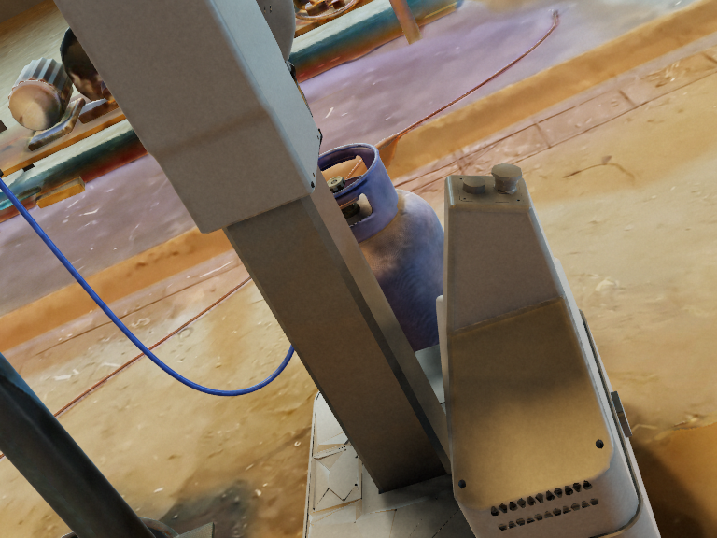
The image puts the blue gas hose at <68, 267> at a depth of 6ft.
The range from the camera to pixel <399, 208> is 6ft.
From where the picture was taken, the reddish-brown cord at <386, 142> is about 9ft away.
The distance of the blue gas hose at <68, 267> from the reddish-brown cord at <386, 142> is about 4ft.
